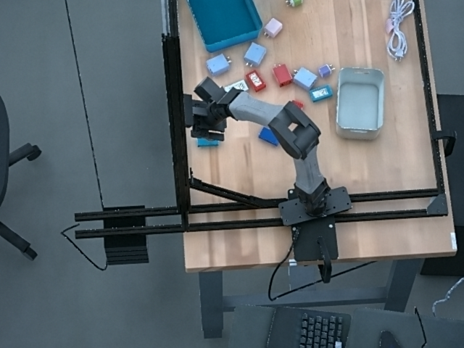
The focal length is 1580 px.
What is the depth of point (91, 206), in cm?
538.0
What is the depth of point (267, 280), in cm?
528.4
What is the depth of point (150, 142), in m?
5.473
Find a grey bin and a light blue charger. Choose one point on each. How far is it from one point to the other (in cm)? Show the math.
Grey bin: at (366, 87), depth ~ 461.4 cm
Light blue charger: at (221, 63), depth ~ 461.5 cm
Offset across the image ~ 42.9 cm
Depth offset = 461.5 - 461.4 = 0.1 cm
Straight-line distance = sqrt(offset across the image**2 + depth offset**2) = sqrt(42.9**2 + 0.1**2) = 42.9 cm
